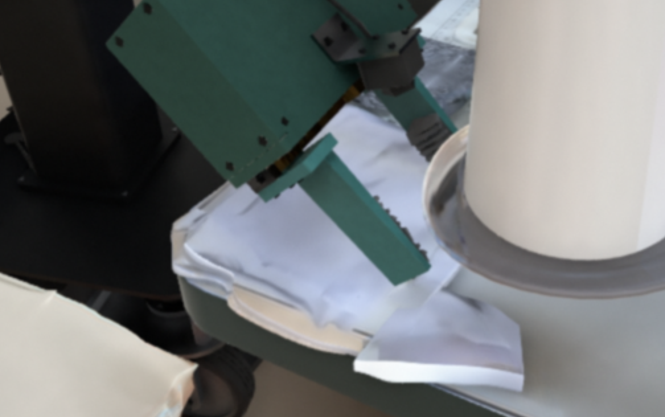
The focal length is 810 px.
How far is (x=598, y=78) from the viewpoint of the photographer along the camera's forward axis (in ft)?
0.799

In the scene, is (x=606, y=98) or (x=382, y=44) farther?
(x=382, y=44)

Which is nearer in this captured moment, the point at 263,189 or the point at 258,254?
the point at 263,189

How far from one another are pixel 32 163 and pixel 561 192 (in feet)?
3.346

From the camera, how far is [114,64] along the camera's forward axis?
1.028m

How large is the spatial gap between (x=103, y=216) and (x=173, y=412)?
0.477 m

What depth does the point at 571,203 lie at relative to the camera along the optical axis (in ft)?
0.892

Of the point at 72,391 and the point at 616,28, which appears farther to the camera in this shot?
the point at 72,391

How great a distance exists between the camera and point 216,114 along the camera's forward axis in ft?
1.159

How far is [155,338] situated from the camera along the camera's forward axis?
1036 mm

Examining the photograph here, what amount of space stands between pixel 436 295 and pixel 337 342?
0.063 metres

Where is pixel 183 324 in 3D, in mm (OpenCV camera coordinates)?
(-194, 151, 1052)

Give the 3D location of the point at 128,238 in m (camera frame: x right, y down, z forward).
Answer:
(-0.259, 0.039, 1.030)

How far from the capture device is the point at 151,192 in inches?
43.45

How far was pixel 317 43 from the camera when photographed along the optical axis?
0.383 m

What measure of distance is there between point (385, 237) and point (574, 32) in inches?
6.67

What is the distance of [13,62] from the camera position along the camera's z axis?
3.291 feet
